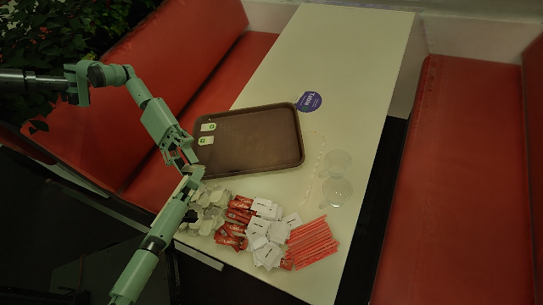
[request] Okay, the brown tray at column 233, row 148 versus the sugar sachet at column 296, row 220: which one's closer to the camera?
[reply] The sugar sachet
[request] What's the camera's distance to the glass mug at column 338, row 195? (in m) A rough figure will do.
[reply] 0.82 meters
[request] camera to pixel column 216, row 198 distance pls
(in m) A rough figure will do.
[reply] 0.83 meters
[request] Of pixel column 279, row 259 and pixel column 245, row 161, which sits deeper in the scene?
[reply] Pixel column 245, row 161
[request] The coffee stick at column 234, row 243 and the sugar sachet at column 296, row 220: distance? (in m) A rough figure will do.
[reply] 0.19 meters
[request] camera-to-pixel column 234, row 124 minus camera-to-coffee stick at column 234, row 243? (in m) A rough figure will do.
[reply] 0.29 meters
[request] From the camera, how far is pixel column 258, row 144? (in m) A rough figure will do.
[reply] 0.98 meters
